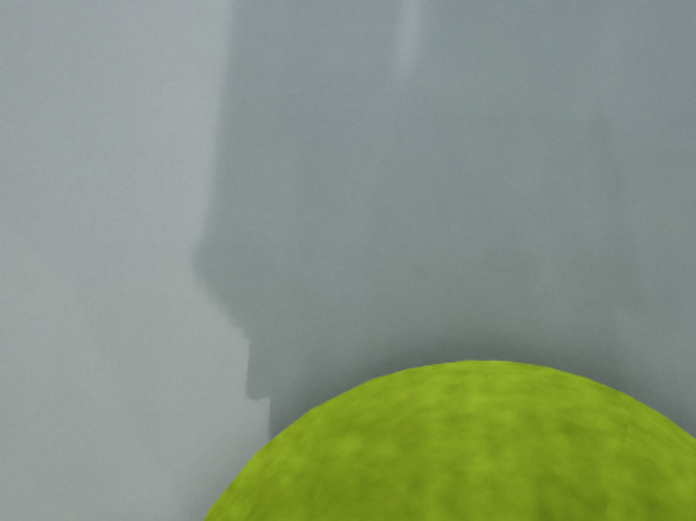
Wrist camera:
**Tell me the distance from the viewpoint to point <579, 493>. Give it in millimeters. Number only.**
100

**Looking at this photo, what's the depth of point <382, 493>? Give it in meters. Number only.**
0.102

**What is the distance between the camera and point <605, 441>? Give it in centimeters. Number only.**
10.6

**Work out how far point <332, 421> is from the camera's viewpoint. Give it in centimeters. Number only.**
11.4

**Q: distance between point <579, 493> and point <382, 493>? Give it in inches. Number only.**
0.6

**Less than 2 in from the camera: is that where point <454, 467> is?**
No

